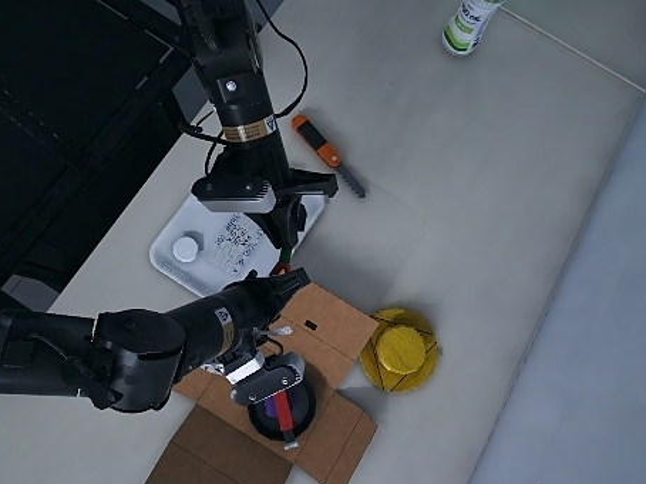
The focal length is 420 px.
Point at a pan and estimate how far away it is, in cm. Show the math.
Location: (286, 433)
Endpoints: (259, 432), (315, 404)
Size in pixels = sqrt((315 - 259)^2 + (432 - 404)^2) = 63 px
Actual size ≈ 9.2 cm
Depth = focal length * actual size / size in pixels = 420 * 9.2 / 63 = 61.3 cm
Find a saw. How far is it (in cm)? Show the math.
Location: (299, 125)
Endpoints: (294, 117), (365, 196)
Size in pixels = sqrt((365 - 294)^2 + (196 - 117)^2) = 106 px
Actual size ≈ 18.5 cm
Depth = focal length * actual size / size in pixels = 420 * 18.5 / 106 = 73.3 cm
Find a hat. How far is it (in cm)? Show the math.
Location: (393, 363)
Endpoints: (388, 391), (411, 311)
Size in pixels = sqrt((411 - 388)^2 + (391 - 311)^2) = 83 px
Actual size ≈ 13.2 cm
Depth = focal length * actual size / size in pixels = 420 * 13.2 / 83 = 66.8 cm
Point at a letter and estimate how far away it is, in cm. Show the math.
Location: (235, 245)
Endpoints: (220, 232), (251, 253)
Size in pixels = sqrt((251 - 220)^2 + (253 - 232)^2) = 37 px
Actual size ≈ 6.1 cm
Depth = focal length * actual size / size in pixels = 420 * 6.1 / 37 = 69.2 cm
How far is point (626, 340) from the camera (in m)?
0.523
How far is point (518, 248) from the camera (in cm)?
75.3
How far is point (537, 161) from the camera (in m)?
0.793
